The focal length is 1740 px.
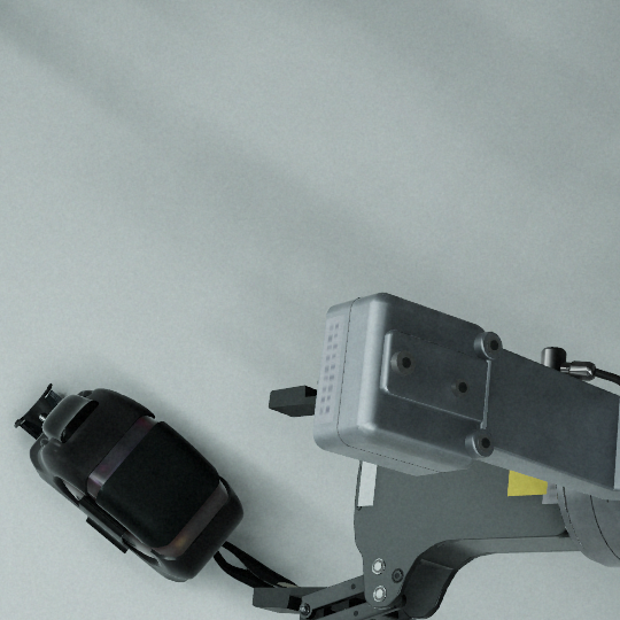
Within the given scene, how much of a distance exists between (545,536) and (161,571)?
21.7cm

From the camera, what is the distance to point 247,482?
2.565 feet

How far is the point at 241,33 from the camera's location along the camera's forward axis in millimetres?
842

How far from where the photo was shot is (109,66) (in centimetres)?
83.2

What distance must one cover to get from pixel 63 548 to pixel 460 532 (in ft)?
0.749

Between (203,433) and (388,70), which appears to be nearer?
(203,433)

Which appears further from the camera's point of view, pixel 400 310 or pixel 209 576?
pixel 209 576

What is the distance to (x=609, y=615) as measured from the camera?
2.551 feet

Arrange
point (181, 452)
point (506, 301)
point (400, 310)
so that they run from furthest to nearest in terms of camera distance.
1. point (506, 301)
2. point (181, 452)
3. point (400, 310)

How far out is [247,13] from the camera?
845mm

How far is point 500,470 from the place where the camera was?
1.988 ft

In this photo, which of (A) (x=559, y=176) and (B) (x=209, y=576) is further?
(A) (x=559, y=176)

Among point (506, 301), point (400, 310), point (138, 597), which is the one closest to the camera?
point (400, 310)

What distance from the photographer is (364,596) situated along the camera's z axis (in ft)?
2.136

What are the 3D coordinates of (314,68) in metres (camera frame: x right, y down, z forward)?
(0.002, -0.117, 0.840)

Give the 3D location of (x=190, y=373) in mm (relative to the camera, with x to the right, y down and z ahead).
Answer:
(-55, 29, 794)

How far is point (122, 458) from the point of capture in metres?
0.696

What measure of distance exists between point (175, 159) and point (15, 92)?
8.3 centimetres

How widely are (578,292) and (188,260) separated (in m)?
0.183

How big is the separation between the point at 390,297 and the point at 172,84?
0.379 m

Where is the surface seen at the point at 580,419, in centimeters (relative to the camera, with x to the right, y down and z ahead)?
(8.0, 3.3, 51.7)

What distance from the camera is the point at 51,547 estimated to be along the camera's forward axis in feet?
2.518

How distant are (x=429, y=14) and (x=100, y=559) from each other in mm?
309
